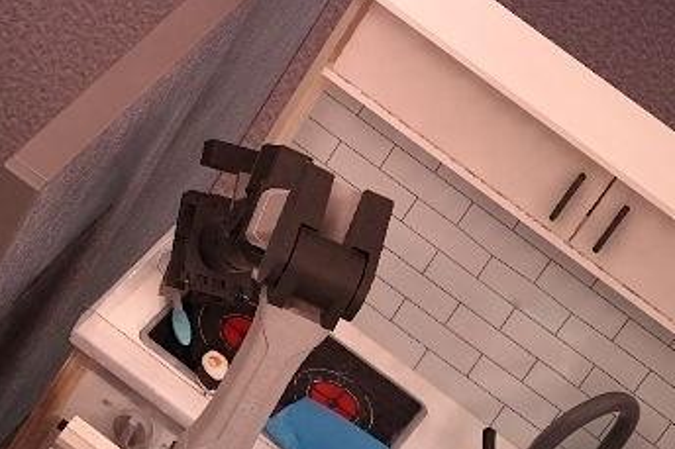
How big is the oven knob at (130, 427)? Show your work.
Actual size ≈ 4.2 cm
Opposite edges: (113, 429), (152, 425)
Apparent size = √((152 − 113)² + (429 − 425)²) = 39 px
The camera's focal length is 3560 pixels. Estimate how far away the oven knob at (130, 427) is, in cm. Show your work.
Depth = focal length × actual size / apparent size = 3560 × 4.2 / 39 = 383.4 cm
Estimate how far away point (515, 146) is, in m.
3.515
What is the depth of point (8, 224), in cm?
337.7
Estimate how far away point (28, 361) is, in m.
4.096
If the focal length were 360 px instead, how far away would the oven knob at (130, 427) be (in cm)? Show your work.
Depth = focal length × actual size / apparent size = 360 × 4.2 / 39 = 38.8 cm
